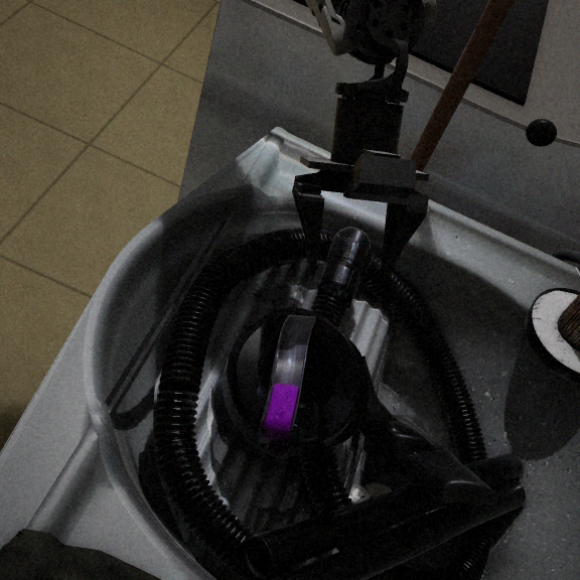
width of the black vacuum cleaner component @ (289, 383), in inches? 6.0 inches
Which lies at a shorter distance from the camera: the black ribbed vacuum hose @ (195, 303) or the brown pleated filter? The black ribbed vacuum hose
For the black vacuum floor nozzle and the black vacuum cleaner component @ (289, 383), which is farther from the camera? The black vacuum floor nozzle
